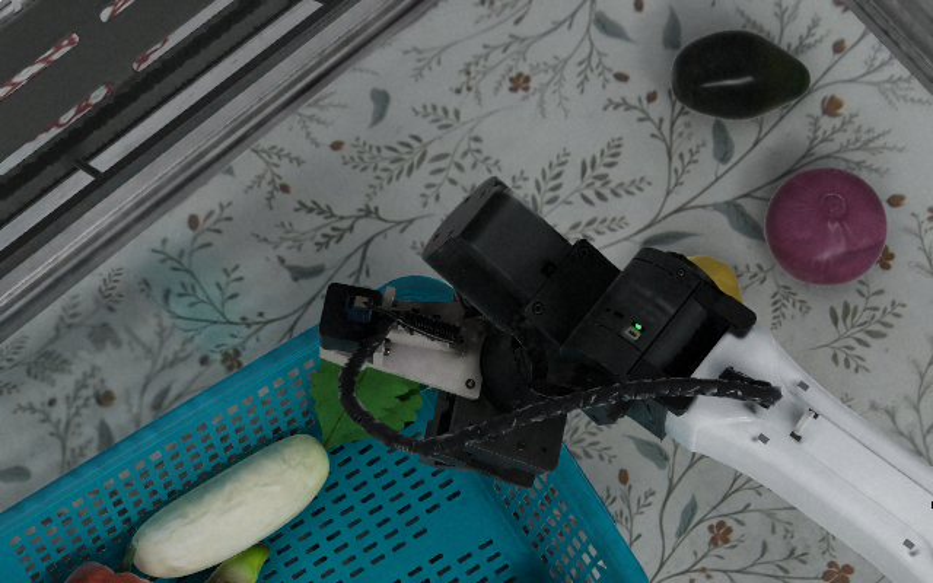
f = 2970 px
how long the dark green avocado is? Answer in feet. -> 0.3
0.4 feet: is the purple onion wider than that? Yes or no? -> No.
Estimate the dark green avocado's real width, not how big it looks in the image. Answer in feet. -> 0.2
